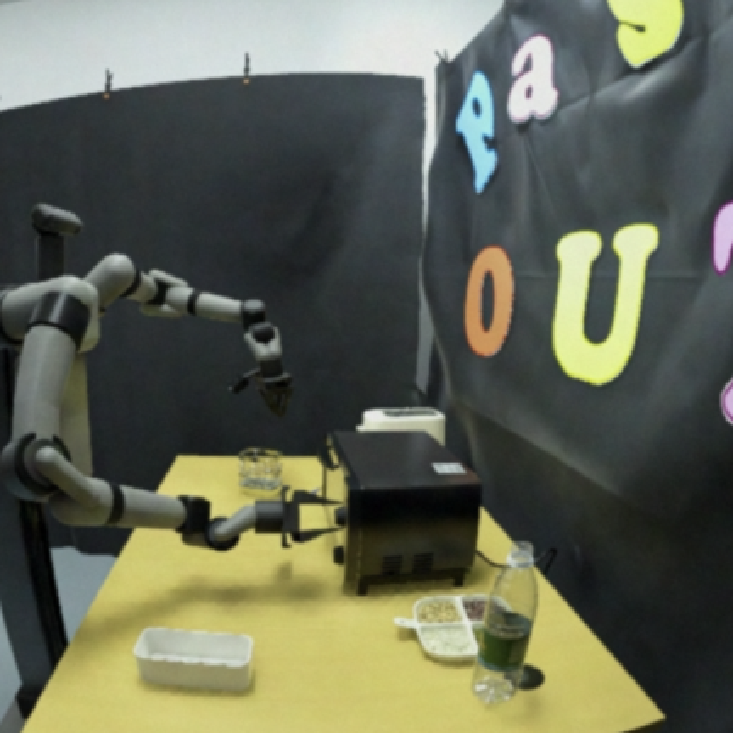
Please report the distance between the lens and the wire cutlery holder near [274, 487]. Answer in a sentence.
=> It's 1.344m away.
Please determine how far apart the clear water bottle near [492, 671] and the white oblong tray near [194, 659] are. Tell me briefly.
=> Straight line: 0.405m.
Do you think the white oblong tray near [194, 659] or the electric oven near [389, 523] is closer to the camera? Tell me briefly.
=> The white oblong tray, I think.
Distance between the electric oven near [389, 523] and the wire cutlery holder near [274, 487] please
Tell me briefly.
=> Close to 0.551m.
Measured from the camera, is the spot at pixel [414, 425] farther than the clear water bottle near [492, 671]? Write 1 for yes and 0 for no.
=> 1
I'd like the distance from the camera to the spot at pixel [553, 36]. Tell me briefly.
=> 1.054m from the camera.
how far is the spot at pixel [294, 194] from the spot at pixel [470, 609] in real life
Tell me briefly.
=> Close to 1.552m.
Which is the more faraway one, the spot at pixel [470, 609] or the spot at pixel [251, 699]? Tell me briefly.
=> Farther: the spot at pixel [470, 609]
